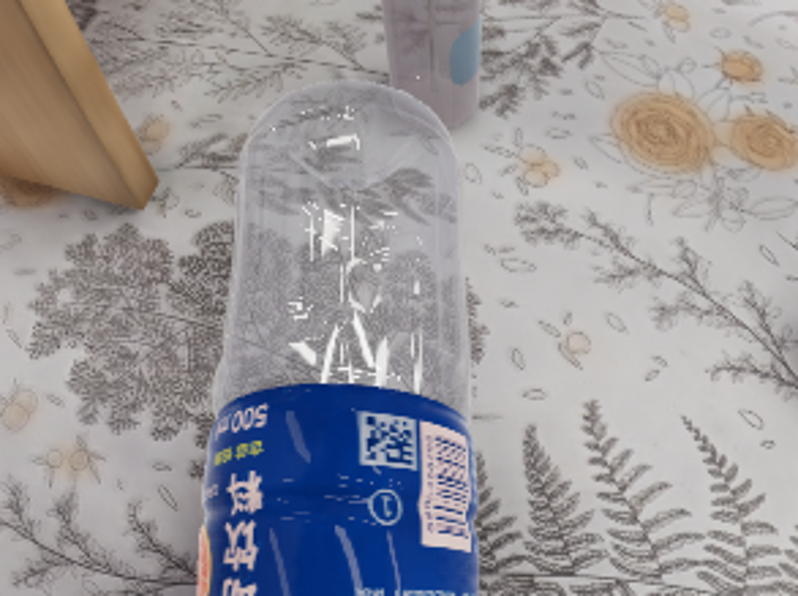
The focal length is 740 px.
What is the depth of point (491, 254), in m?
0.235
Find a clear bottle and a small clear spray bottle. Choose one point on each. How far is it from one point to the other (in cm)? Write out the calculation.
Clear bottle: at (298, 499), depth ≈ 14.2 cm
Small clear spray bottle: at (434, 66), depth ≈ 23.0 cm
Gap in the image plane ≈ 12.0 cm
Depth gap = 23.0 − 14.2 = 8.8 cm
Total distance = √(gap in the image plane² + depth gap²) = √(12.0² + 8.8²) = 14.9 cm
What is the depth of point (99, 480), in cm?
21.4
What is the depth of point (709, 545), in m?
0.185
